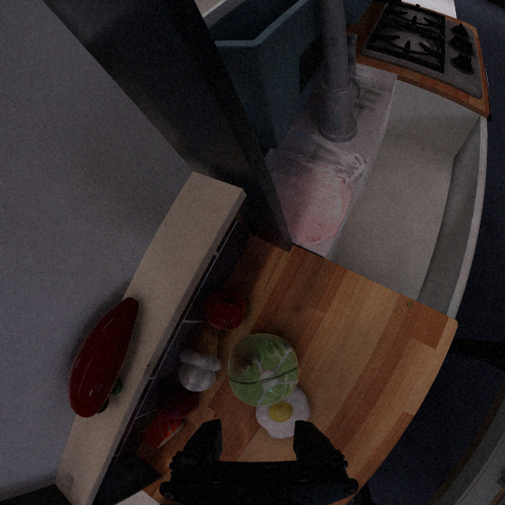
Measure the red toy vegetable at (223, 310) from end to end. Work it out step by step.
True size ≈ 3.8 cm
Edge pixels: (204, 310), (245, 310)
Size in the image = 245 - 204 = 41 px
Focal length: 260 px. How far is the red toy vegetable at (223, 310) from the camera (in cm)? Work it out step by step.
Distance = focal length * true size / size in the image = 260 * 3.8 / 41 = 24.1 cm
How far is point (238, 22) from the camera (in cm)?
15.1
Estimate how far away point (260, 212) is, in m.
0.189
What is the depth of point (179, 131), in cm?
12.0
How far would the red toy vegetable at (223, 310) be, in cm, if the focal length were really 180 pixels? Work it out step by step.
Distance = focal length * true size / size in the image = 180 * 3.8 / 41 = 16.7 cm
